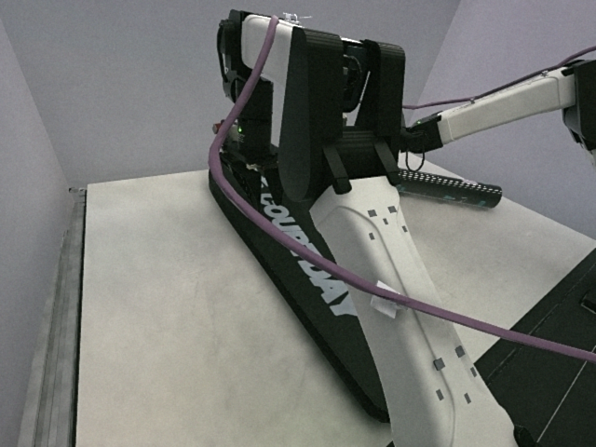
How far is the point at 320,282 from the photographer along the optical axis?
1.318ft

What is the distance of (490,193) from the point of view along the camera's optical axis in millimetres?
701

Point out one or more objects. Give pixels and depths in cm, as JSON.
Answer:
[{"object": "black shuttlecock tube", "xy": [488, 193], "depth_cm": 70.1}]

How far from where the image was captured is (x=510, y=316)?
433mm

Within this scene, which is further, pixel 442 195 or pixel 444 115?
pixel 442 195

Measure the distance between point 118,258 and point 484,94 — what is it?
0.70 metres

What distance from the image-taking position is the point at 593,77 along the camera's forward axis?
350 mm

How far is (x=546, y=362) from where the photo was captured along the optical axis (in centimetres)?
37.1

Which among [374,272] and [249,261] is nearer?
[374,272]

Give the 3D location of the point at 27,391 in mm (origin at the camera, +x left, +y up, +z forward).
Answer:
(323, -201, 300)

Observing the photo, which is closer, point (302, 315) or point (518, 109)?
point (302, 315)

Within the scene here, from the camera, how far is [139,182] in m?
0.63

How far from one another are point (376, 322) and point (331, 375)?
19.1cm

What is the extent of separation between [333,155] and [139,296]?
0.36 metres

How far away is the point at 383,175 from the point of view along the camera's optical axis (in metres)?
0.21

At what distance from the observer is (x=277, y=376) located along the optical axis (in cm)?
31.3

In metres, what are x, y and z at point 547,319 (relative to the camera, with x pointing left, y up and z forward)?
(-0.430, -0.166, 0.433)

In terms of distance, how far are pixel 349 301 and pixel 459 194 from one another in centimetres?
54.4
